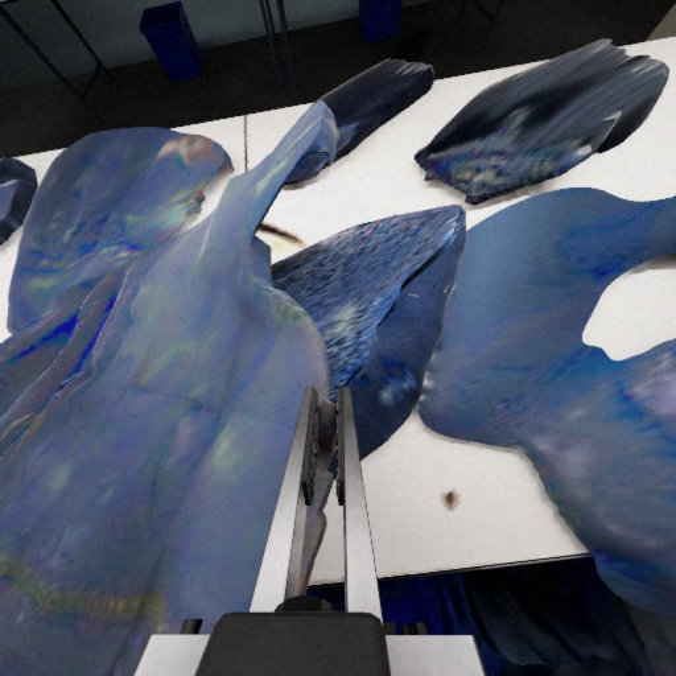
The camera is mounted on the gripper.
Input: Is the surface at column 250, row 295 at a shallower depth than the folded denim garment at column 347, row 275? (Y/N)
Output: Y.
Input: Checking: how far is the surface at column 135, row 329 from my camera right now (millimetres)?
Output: It's 272 mm away.
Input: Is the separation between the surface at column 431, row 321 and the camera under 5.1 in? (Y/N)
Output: N.
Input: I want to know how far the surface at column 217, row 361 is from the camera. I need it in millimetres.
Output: Around 205 mm.
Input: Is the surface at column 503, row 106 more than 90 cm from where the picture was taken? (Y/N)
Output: N.
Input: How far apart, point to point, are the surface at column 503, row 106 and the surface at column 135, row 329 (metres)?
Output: Just about 0.90 m.
